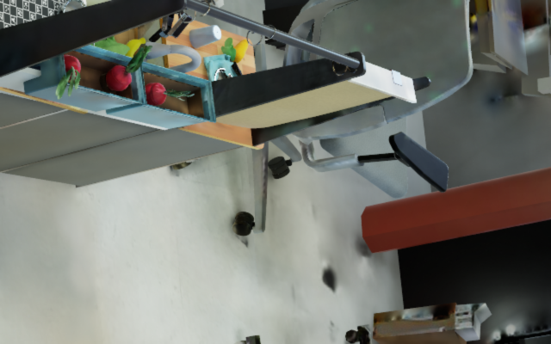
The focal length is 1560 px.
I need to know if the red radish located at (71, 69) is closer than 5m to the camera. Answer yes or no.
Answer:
yes
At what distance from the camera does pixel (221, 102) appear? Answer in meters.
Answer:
3.58m
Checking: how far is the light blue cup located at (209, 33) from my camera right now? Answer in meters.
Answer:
3.75m
